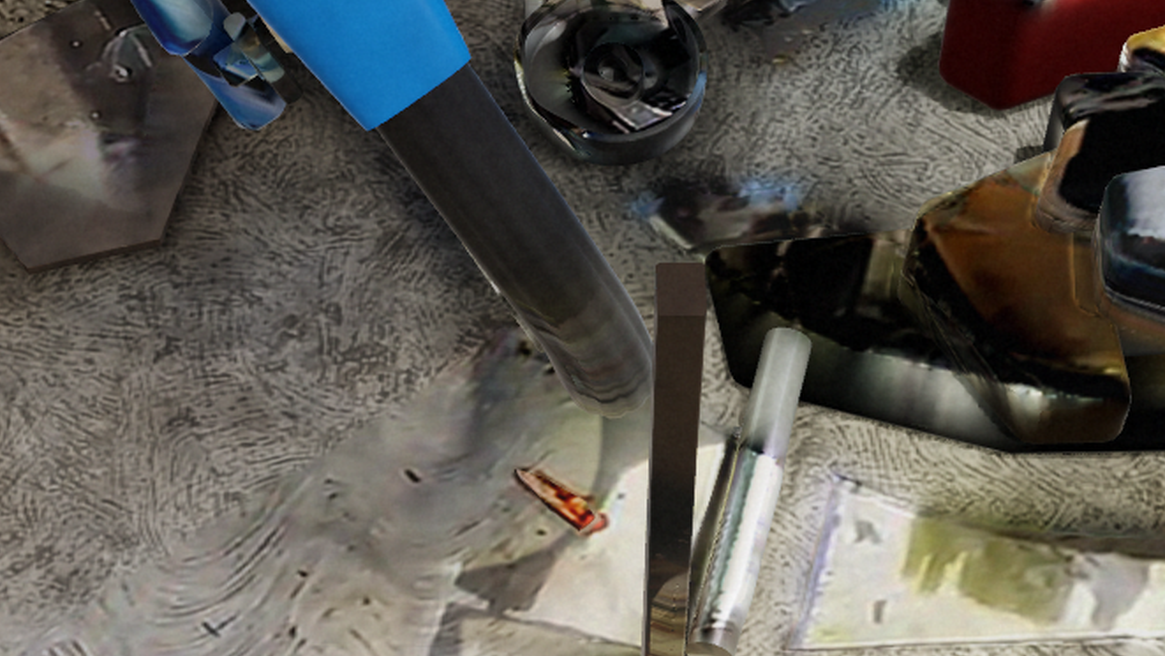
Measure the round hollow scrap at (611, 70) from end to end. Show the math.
Actual size ~ 11.8 cm
Edge pixels: (544, 3), (682, 141)
Size in the image = sqrt((682 - 544)**2 + (141 - 3)**2) = 195 px
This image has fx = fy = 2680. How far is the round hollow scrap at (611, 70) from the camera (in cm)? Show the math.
Distance = focal length * actual size / size in the image = 2680 * 11.8 / 195 = 162.2 cm
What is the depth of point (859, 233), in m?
1.588
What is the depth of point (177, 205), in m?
1.601
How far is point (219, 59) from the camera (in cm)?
136.8
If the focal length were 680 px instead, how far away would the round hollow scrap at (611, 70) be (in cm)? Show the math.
Distance = focal length * actual size / size in the image = 680 * 11.8 / 195 = 41.1 cm
